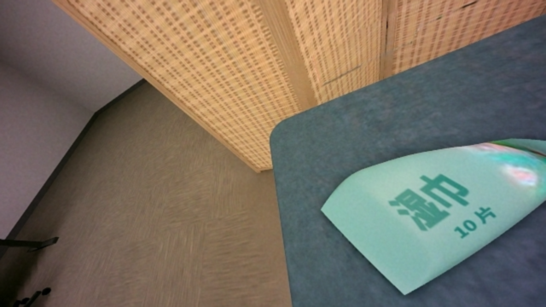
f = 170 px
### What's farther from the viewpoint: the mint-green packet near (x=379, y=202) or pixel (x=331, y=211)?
Pixel (x=331, y=211).

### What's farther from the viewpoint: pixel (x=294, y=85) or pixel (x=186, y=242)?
Pixel (x=186, y=242).

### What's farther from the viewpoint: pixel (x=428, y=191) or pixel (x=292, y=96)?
Pixel (x=292, y=96).

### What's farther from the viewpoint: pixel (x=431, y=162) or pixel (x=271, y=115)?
Pixel (x=271, y=115).

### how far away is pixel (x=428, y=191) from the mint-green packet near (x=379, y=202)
39 mm.

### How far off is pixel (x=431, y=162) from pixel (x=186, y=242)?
1430 mm.

